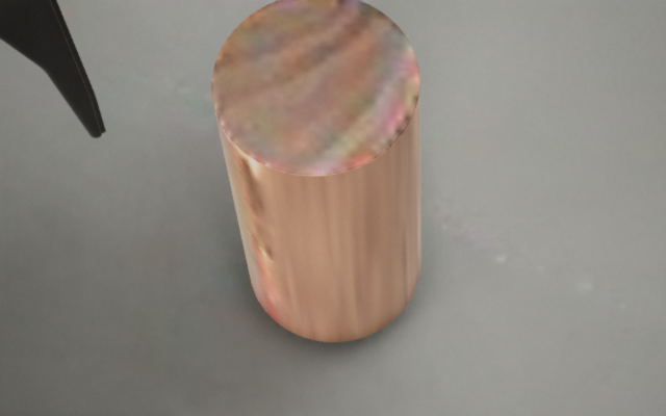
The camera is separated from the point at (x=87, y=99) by 15 inches.
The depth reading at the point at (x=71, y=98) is 14 inches.
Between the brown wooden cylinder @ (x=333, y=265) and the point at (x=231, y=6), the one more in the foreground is the brown wooden cylinder @ (x=333, y=265).
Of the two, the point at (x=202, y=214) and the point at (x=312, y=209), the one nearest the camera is the point at (x=312, y=209).
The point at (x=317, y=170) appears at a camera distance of 15 inches.
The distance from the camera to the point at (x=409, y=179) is 16 inches.
